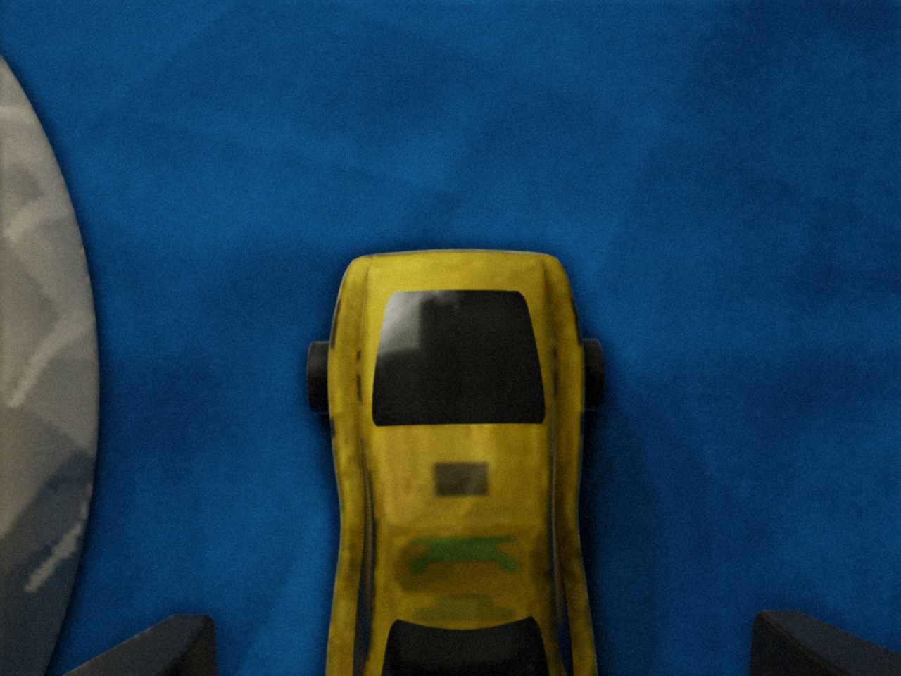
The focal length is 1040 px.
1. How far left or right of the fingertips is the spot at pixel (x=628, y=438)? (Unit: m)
right 0.022
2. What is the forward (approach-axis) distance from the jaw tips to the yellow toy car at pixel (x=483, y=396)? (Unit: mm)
19
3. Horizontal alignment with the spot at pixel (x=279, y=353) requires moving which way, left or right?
left
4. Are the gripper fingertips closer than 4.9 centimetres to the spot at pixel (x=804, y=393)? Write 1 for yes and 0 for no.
0
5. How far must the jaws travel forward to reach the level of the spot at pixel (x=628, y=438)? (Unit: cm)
3.5
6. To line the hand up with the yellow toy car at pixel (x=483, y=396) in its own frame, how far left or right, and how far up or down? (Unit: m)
right 0.001, up 0.024
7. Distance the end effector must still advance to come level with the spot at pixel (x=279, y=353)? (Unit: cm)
4.1
